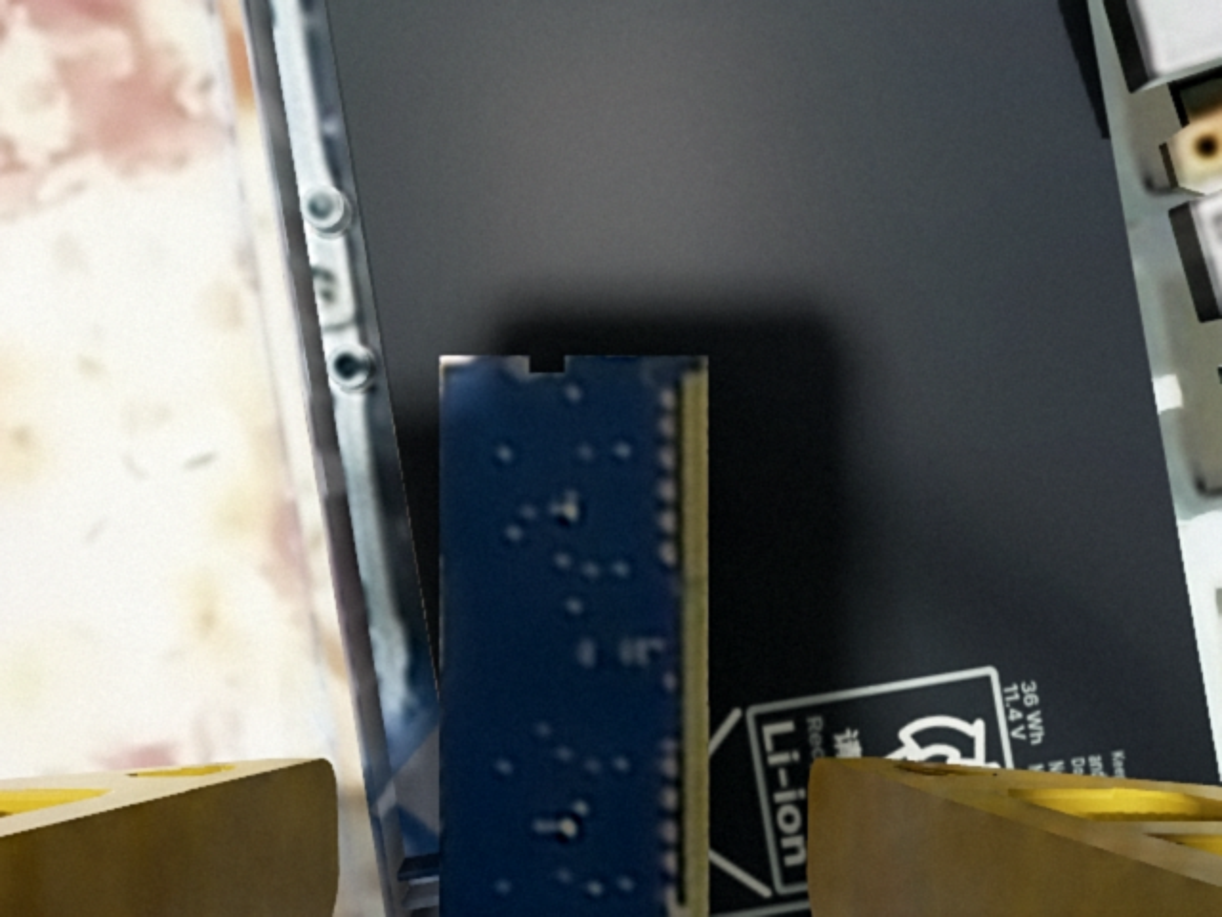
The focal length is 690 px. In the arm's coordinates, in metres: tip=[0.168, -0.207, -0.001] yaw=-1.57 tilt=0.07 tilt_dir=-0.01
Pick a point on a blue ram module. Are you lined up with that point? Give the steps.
Blue ram module: at (541, 768)
Going straight down, the gripper lands at: (578, 767)
Offset right in the image ≈ -0.004 m
Offset up in the image ≈ 0.000 m
Image right, in the arm's axes = (cos(yaw), sin(yaw)) = (cos(-1.57), sin(-1.57)) = (0.001, -1.000)
Image up, in the arm's axes = (-sin(yaw), cos(yaw)) = (1.000, 0.001)
Move = offset right * image right + offset up * image up = -0.004 * (0.001, -1.000) + 0.000 * (1.000, 0.001) = (0.000, 0.004) m
New position = tip + move = (0.168, -0.207) + (0.000, 0.004) = (0.168, -0.203) m
Distance to move = sqrt(0.000^2 + 0.004^2) = 0.004 m
Lined up (within 0.02 m)? 0.004 < 0.02, so yes
